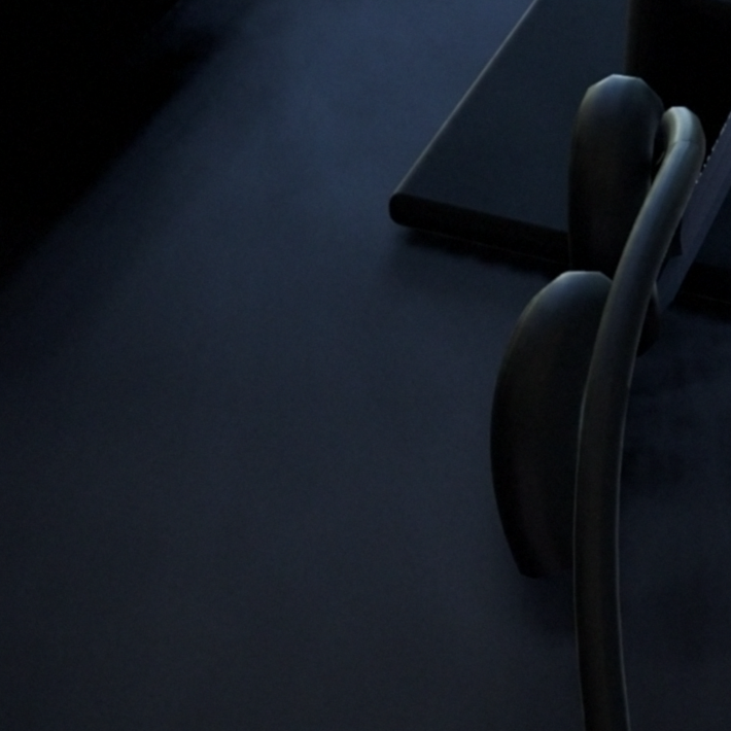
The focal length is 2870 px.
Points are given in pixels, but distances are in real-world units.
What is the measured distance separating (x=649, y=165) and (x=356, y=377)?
4.7 centimetres

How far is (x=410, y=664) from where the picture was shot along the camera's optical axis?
31.3 centimetres

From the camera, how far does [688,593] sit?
1.052 ft

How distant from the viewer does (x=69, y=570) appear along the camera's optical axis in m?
0.33

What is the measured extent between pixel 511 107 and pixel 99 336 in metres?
0.07

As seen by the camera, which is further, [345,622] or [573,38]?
[573,38]

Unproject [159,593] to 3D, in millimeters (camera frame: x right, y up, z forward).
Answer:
(-23, -25, 322)

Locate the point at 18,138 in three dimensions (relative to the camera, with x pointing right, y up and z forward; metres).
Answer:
(-0.043, 0.028, 0.359)

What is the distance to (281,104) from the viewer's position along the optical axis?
39.9 centimetres

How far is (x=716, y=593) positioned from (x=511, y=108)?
0.09 meters

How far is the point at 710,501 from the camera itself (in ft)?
1.09

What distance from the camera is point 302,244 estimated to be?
14.69 inches

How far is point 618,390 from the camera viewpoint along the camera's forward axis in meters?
0.23

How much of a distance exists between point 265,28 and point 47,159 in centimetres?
4.3

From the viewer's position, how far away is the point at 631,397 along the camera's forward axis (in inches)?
13.68

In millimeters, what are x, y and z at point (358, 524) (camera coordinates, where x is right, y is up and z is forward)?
(-1, -18, 331)

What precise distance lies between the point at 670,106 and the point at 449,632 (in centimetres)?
8.5

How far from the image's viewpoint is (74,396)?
35.0 centimetres

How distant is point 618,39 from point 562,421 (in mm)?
105
